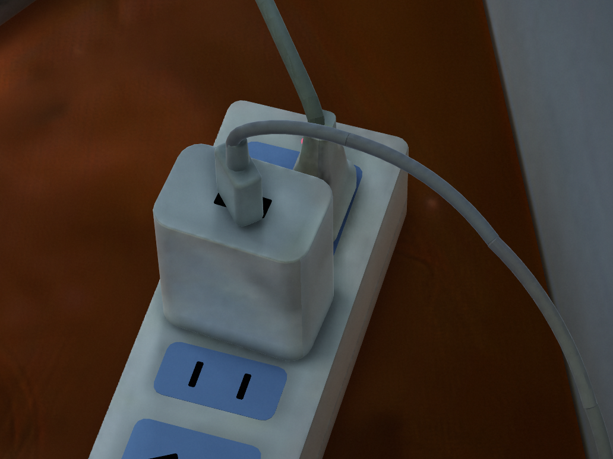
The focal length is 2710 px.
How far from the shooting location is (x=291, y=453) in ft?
2.206

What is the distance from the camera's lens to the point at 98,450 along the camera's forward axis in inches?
26.52

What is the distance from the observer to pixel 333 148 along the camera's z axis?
0.689 m

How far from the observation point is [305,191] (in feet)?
2.168

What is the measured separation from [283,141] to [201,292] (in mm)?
68

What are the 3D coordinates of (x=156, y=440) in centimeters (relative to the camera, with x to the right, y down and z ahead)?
(-3.7, 5.3, 67.5)

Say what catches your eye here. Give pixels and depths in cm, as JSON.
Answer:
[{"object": "white charger", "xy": [281, 253], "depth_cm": 65.1}, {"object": "usb plug", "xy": [240, 185], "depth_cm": 64.1}, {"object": "white charging cable", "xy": [525, 273], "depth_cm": 61.2}]

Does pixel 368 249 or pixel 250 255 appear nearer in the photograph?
pixel 250 255

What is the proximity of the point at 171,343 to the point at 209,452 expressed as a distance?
0.110 feet

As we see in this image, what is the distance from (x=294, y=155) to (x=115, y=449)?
3.93 inches

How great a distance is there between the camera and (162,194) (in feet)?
2.168

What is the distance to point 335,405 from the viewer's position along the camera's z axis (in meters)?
0.708

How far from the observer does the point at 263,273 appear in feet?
2.153

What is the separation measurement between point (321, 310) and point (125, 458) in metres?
0.062

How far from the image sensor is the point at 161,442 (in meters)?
0.674

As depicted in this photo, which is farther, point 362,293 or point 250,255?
point 362,293

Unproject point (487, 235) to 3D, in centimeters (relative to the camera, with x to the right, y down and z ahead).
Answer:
(4.1, 0.1, 61.2)
